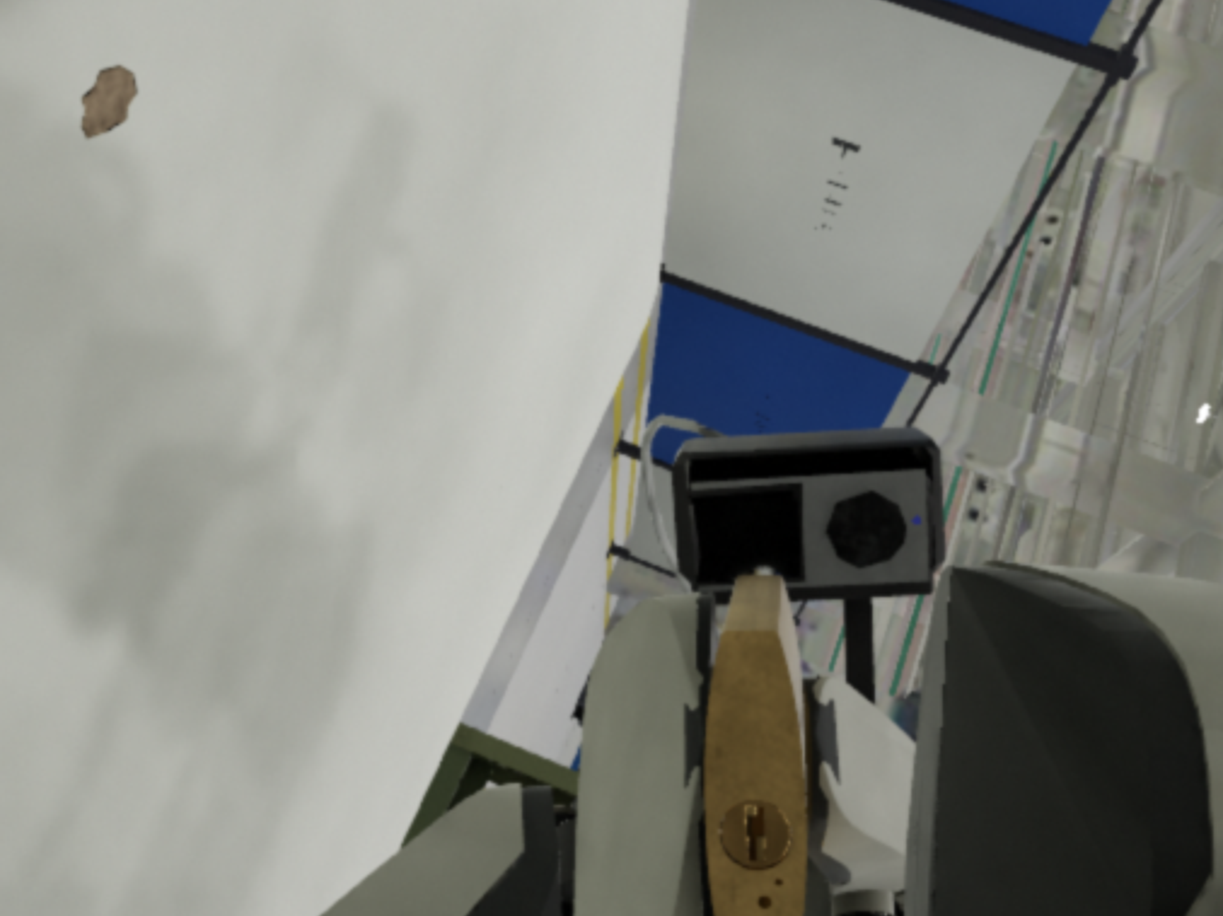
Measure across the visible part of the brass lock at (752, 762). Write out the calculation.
Actual span: about 1.2 cm
Opposite edges: (703, 764), (804, 761)
Span in the image = sqrt((804 - 703)^2 + (764 - 761)^2) = 101 px
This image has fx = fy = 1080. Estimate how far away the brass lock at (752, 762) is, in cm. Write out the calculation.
Depth = focal length * actual span / span in the image = 1080 * 1.2 / 101 = 12.8 cm
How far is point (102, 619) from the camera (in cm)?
25.3
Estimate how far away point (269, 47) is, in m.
0.234
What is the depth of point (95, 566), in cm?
24.3
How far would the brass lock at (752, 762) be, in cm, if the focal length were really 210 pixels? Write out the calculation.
Depth = focal length * actual span / span in the image = 210 * 1.2 / 101 = 2.5 cm
